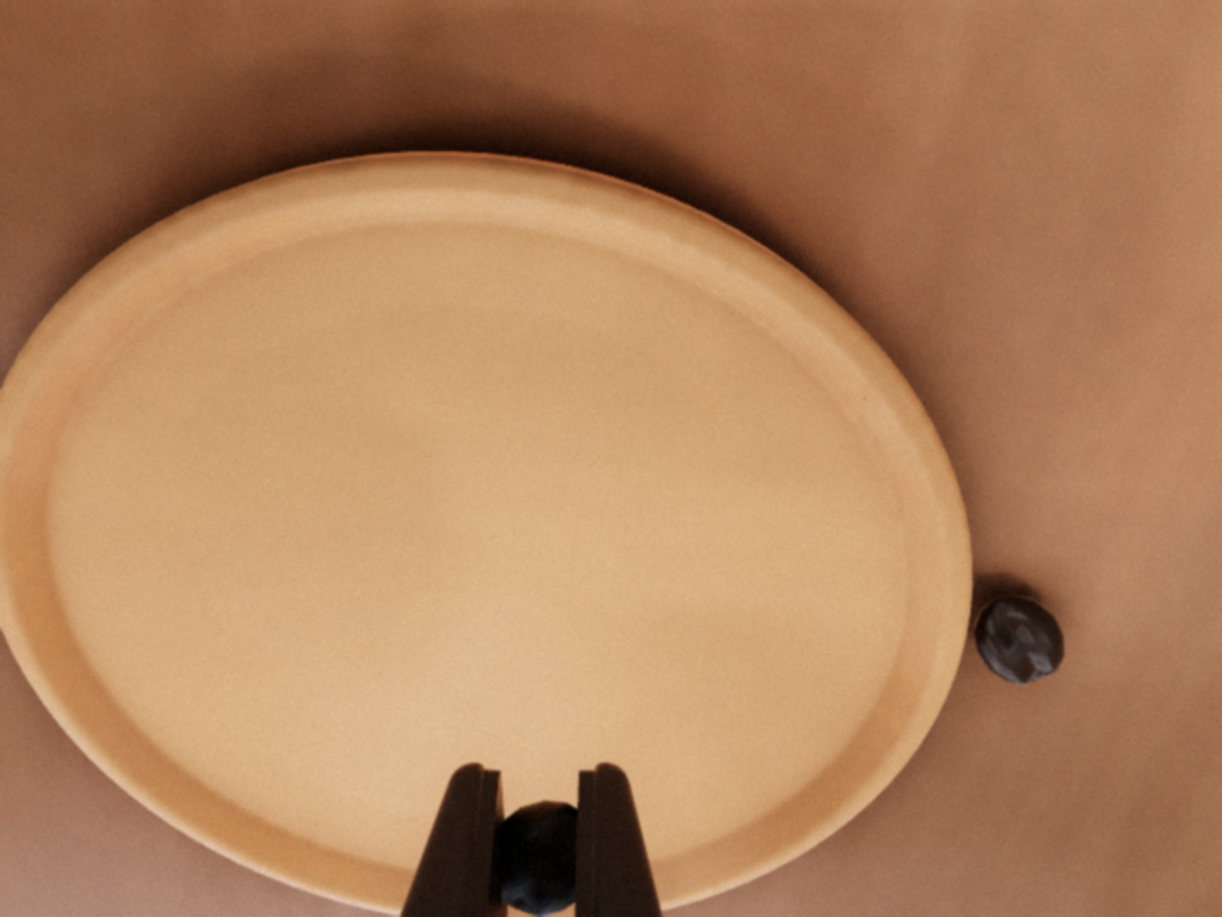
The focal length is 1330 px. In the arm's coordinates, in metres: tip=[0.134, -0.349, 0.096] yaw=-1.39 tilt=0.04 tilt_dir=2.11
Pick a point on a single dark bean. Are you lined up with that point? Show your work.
Single dark bean: at (1004, 624)
Spot straight below the gripper: (572, 586)
Error right in the picture ≈ 0.038 m
Error up in the picture ≈ -0.006 m
Picture right, in the arm's axes = (cos(yaw), sin(yaw)) = (cos(-1.39), sin(-1.39)) = (0.180, -0.984)
Picture up, in the arm's axes = (-sin(yaw), cos(yaw)) = (0.984, 0.180)
Move = error right · picture right + error up · picture up = 0.038 · (0.180, -0.984) + (-0.006) · (0.984, 0.180) = (0.001, -0.038) m
New position = tip + move = (0.134, -0.349) + (0.001, -0.038) = (0.135, -0.387) m
Length of the move = √(0.001² + (-0.038)²) = 0.038 m
Lined up (within 0.02 m)? 0.038 ≥ 0.02, so no
